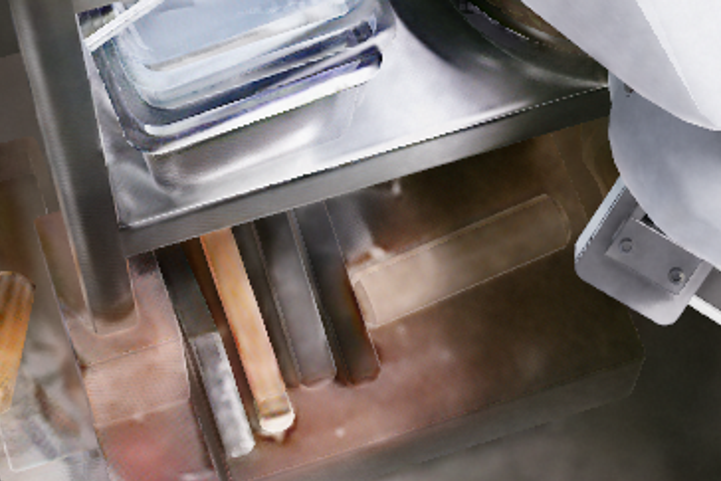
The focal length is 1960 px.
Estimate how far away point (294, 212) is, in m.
1.554
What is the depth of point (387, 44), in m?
1.223
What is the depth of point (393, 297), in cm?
153.0
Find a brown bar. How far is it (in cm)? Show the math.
Location: (523, 234)
Opposite edges: (358, 303), (566, 215)
Apparent size = sqrt((566 - 358)**2 + (303 - 215)**2) = 226 px
Physical size ~ 18.0 cm
Depth = focal length * physical size / apparent size = 1960 * 18.0 / 226 = 156.1 cm
